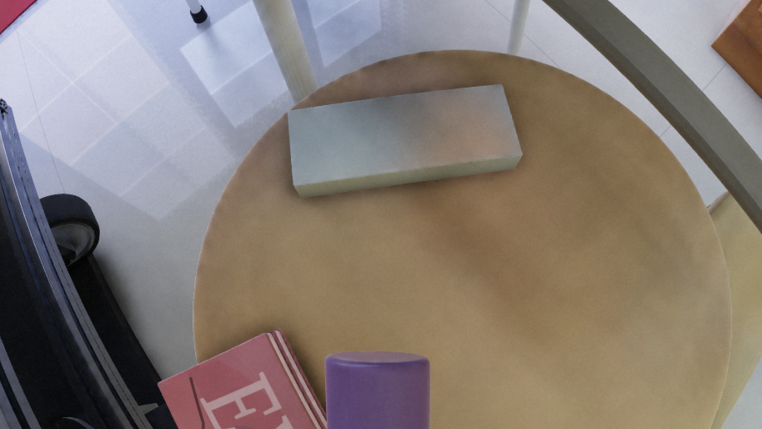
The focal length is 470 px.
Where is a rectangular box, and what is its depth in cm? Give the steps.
Position in the image: (374, 155)
Edges: (291, 154), (514, 124)
Span in the image = √((514 − 291)² + (154 − 124)²) = 225 px
Real span ≈ 11.4 cm
Distance = focal length × real span / span in the image = 470 × 11.4 / 225 = 23.8 cm
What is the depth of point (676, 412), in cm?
20.2
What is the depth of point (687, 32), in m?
0.769
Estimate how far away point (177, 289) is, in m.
0.616
